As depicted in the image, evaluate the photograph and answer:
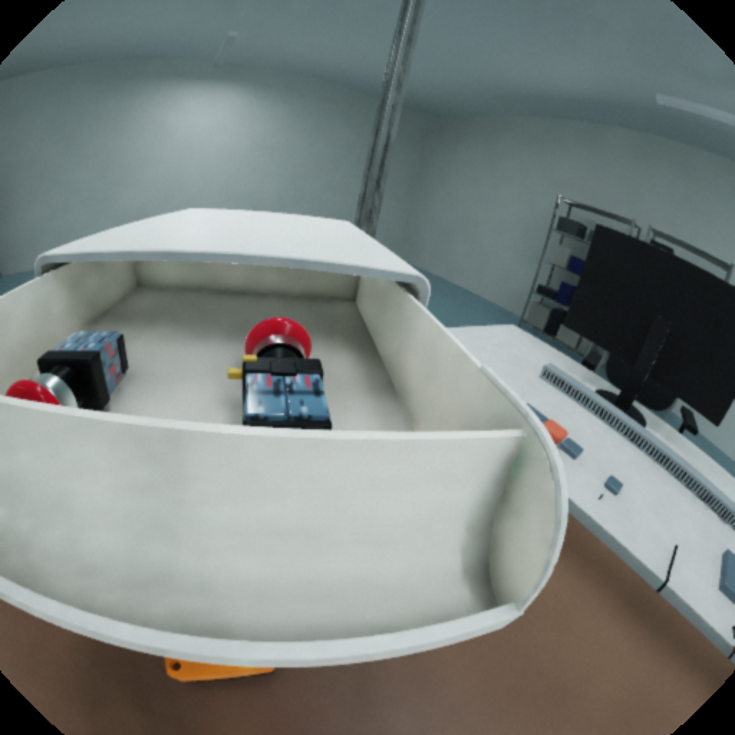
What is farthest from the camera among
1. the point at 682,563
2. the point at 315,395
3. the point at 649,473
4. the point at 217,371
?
the point at 649,473

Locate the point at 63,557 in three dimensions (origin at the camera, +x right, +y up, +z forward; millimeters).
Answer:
(-100, -62, 61)

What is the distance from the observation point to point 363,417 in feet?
0.596

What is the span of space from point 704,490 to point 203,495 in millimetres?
942

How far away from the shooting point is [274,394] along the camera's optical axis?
0.437 ft

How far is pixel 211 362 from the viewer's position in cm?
19.9

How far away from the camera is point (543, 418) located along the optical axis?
0.629m

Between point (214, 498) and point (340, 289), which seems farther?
point (340, 289)

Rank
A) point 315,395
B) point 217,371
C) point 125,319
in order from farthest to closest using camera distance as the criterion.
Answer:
point 125,319 > point 217,371 > point 315,395

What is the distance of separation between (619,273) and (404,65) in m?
0.791

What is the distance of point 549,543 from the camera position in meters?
0.075

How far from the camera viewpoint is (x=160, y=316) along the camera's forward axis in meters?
0.243

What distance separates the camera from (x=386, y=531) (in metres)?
0.091

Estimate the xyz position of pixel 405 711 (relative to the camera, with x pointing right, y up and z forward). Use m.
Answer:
(0.033, -0.295, 0.169)

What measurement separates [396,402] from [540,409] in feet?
2.040

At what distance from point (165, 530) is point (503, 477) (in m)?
0.106

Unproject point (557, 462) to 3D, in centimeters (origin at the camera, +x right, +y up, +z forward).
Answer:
(5.3, -2.7, 7.9)

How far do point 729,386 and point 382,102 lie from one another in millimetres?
1110

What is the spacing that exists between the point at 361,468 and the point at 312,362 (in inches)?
3.28

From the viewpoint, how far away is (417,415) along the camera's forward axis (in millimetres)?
177

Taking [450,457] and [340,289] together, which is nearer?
[450,457]

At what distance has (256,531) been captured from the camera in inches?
3.21

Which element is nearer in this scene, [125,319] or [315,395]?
[315,395]
